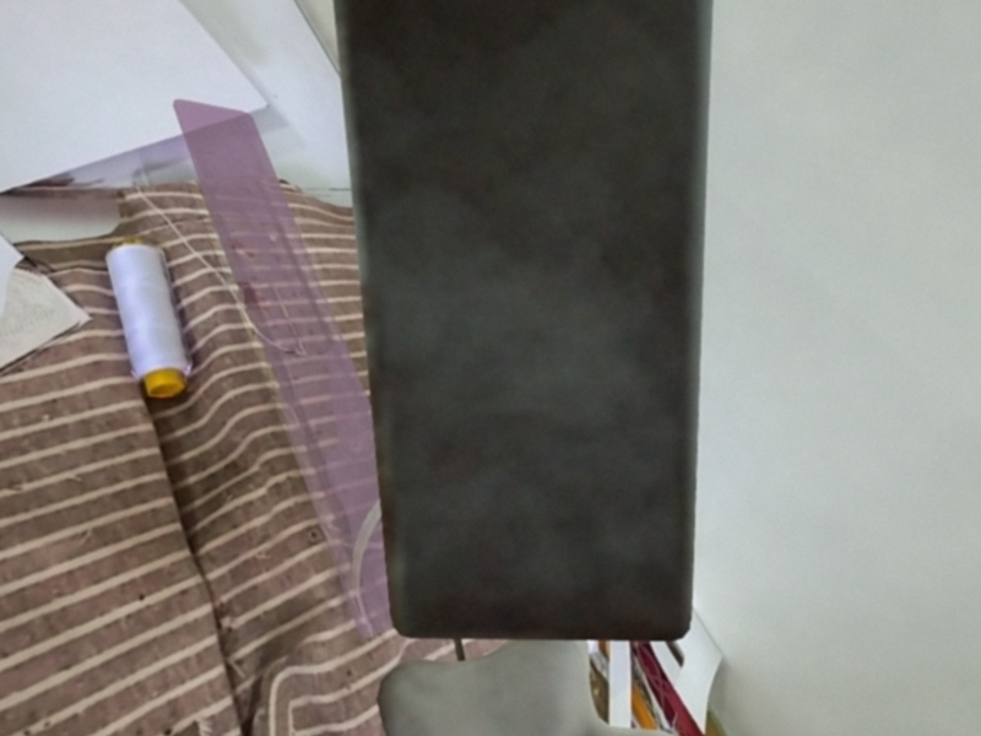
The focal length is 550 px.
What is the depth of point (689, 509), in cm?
3.9
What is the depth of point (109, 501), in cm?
17.9
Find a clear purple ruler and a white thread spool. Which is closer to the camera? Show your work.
Clear purple ruler: at (253, 217), depth ≈ 25.5 cm
White thread spool: at (136, 269), depth ≈ 20.8 cm
Comparison: 20.8 < 25.5
Closer to the camera: white thread spool
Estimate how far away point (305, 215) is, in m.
0.278
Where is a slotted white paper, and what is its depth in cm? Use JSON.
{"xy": [702, 656], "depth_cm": 30.1}
